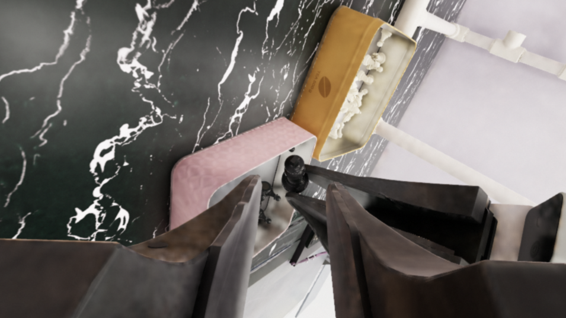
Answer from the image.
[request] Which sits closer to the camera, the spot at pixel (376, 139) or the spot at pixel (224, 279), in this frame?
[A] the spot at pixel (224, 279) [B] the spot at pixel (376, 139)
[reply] A
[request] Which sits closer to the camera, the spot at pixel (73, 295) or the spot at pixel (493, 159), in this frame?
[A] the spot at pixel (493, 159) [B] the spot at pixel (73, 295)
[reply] B
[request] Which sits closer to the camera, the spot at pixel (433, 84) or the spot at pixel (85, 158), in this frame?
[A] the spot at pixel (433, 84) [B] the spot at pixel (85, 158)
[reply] B
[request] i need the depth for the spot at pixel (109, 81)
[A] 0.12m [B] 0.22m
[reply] B
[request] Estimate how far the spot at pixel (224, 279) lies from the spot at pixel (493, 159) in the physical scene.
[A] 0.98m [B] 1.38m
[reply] A
